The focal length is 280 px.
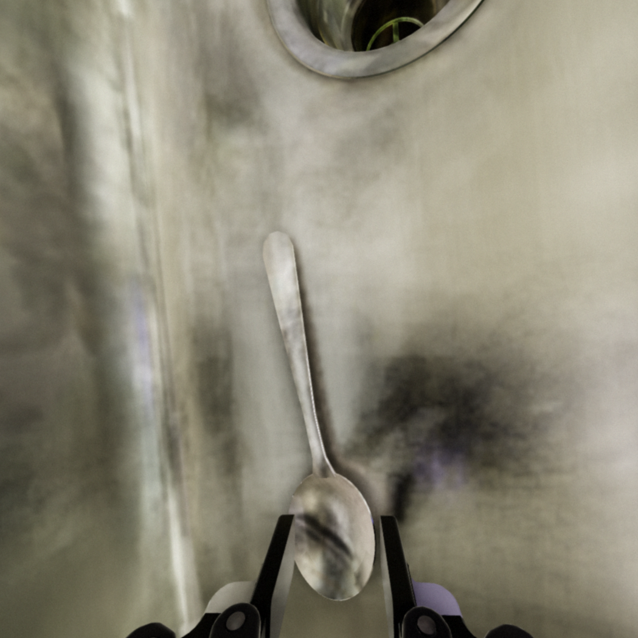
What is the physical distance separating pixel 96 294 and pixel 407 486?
158 millimetres

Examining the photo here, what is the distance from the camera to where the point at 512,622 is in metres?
0.11

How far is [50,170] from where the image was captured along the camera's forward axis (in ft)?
0.39

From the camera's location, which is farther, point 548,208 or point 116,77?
point 116,77

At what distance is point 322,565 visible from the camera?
13.1cm

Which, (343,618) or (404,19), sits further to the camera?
(404,19)

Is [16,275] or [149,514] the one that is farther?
[149,514]

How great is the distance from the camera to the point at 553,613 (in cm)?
10.5

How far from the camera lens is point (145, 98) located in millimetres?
144

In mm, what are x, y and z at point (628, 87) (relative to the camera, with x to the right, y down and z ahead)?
(106, -79, 81)

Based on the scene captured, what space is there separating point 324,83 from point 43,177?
4.86 inches

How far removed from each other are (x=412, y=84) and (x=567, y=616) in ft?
0.70

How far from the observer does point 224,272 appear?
0.488ft

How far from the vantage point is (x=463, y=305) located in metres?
0.11

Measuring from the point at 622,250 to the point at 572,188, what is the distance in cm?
2.7

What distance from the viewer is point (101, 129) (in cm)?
13.4

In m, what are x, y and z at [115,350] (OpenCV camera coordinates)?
(-0.090, 0.013, 0.139)
